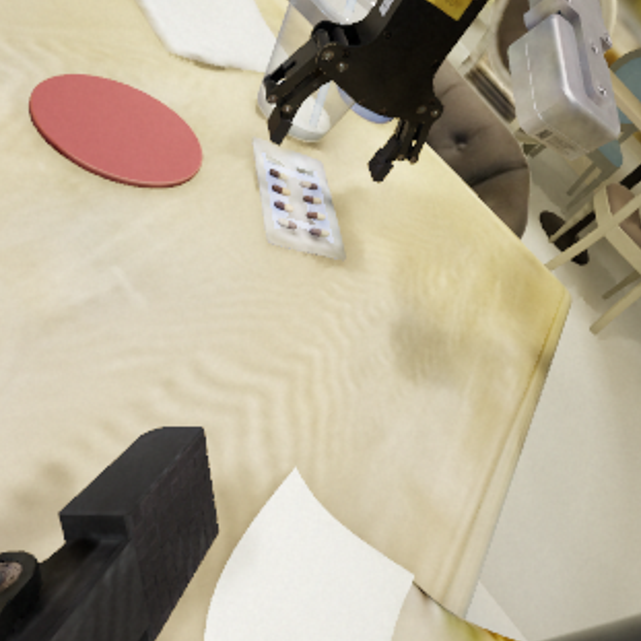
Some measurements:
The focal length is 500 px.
(1) Is the spot at pixel <87, 97> farther from the camera than the spot at pixel <551, 91>, or is it the other way around?
Solution: It's the spot at pixel <87, 97>.
(2) Does the spot at pixel <427, 11> appear deeper in the image than the spot at pixel <149, 186>? (Y/N)
Solution: N
(3) Of the spot at pixel <180, 126> and the spot at pixel <42, 108>, which is a longer way from the camera?
Solution: The spot at pixel <180, 126> is farther.
